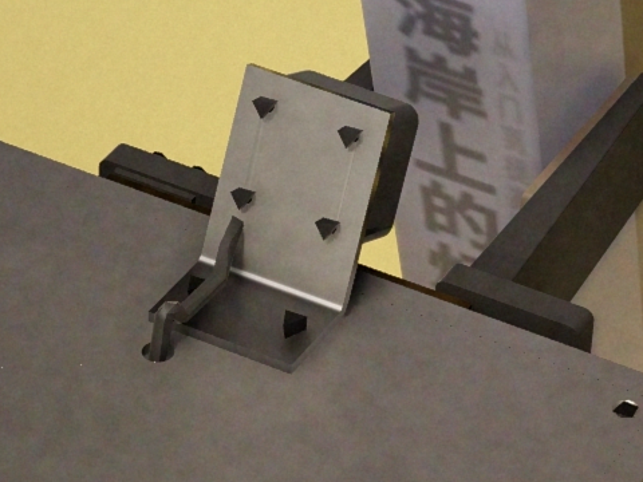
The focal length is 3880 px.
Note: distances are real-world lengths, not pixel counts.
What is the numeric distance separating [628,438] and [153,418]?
76 mm

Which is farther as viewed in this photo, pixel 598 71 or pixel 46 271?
pixel 598 71

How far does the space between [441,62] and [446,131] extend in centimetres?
2.0

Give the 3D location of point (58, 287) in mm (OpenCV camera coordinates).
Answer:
(-44, 8, 646)

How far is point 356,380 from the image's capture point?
62.9 centimetres

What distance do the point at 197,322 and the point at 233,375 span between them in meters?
0.013

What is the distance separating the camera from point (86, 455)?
2.007ft

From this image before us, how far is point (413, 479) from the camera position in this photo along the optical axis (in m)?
0.610

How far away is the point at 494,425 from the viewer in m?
0.621

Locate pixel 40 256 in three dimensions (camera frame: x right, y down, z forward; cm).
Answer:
(-4.7, 0.3, 65.3)

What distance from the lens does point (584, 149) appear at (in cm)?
69.9

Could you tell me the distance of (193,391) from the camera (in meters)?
0.625

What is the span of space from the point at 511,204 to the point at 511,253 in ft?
0.119

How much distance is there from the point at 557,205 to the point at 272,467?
98 millimetres

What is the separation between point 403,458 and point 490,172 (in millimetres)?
103

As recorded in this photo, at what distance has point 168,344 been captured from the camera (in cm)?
63.2

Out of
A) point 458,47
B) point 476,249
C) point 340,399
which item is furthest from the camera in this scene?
point 476,249

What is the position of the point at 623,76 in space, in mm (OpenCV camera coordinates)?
(56, -31, 721)

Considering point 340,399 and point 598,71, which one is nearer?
point 340,399

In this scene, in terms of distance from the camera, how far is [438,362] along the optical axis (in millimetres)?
634

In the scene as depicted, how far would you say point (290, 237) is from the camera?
0.643m

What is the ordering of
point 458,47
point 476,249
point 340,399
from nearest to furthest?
point 340,399 < point 458,47 < point 476,249

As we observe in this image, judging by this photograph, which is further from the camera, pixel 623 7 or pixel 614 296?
pixel 614 296
